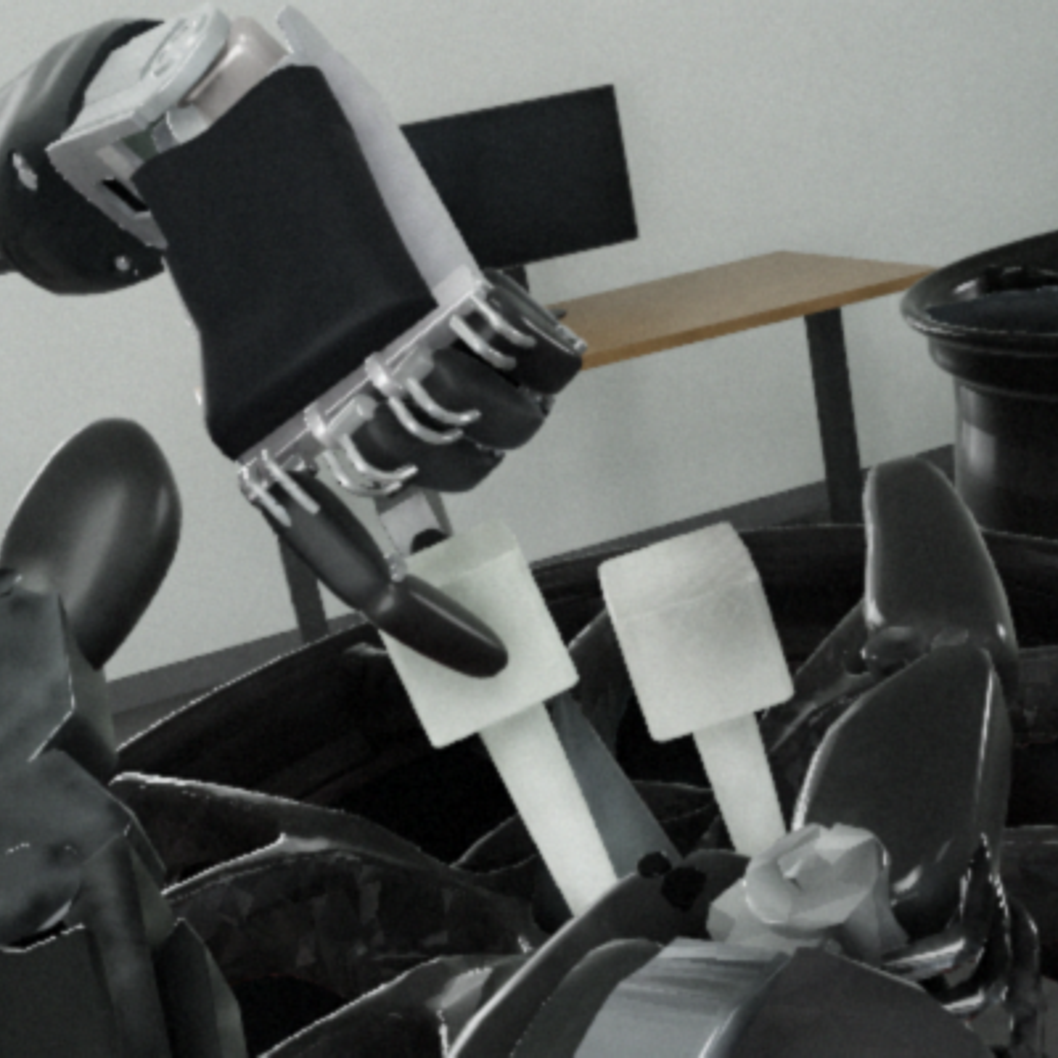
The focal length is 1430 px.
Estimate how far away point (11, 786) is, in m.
0.148
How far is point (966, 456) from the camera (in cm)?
102.7
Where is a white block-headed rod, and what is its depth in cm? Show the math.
Pixel: (718, 665)
Opposite edges: (645, 719), (787, 671)
Apparent size = √((787 - 645)² + (719 - 671)²) = 150 px
Physical size ≈ 4.1 cm
Distance from the camera = focal length · physical size / apparent size = 1430 · 4.1 / 150 = 39.1 cm
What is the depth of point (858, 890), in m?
0.118
